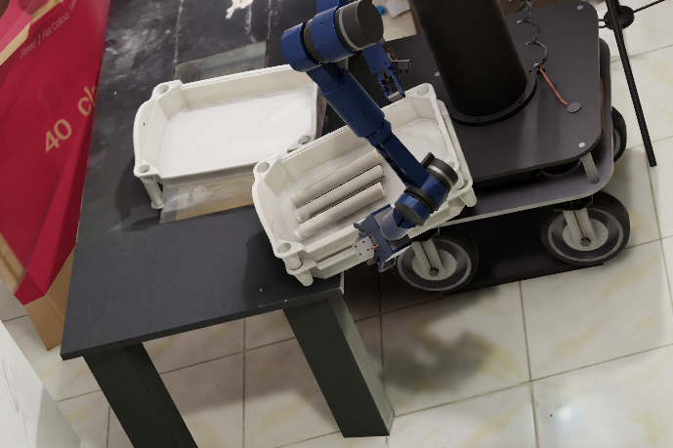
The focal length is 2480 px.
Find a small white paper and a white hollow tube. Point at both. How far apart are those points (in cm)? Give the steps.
Small white paper: pixel (398, 8), depth ≈ 590.9 cm
White hollow tube: pixel (306, 193), depth ≈ 471.0 cm
Offset across the image ≈ 48.8 cm
Depth offset = 590.9 − 471.0 = 119.9 cm
Straight-line distance = √(offset across the image² + depth offset²) = √(48.8² + 119.9²) = 129.5 cm
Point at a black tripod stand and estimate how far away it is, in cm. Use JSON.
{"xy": [620, 14], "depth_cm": 540.8}
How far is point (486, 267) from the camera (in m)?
5.133
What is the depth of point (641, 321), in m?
4.912
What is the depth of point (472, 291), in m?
5.129
